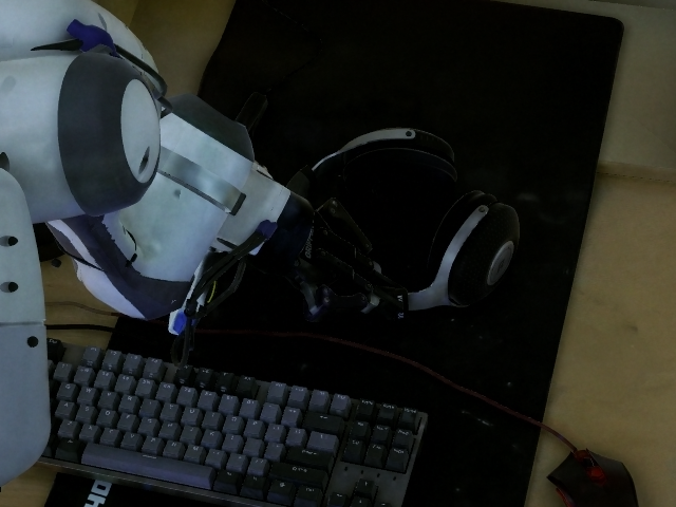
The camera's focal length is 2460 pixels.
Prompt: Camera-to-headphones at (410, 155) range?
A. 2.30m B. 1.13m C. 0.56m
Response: A. 2.30m

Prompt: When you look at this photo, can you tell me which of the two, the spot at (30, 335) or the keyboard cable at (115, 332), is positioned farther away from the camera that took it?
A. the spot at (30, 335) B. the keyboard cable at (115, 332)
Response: B. the keyboard cable at (115, 332)

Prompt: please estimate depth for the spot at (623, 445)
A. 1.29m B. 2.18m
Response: B. 2.18m

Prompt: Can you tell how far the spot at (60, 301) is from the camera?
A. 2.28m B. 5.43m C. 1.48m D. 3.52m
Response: A. 2.28m

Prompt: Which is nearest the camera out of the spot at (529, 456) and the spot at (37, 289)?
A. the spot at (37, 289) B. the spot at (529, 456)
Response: A. the spot at (37, 289)

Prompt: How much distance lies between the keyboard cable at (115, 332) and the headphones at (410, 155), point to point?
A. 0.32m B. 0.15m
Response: A. 0.32m

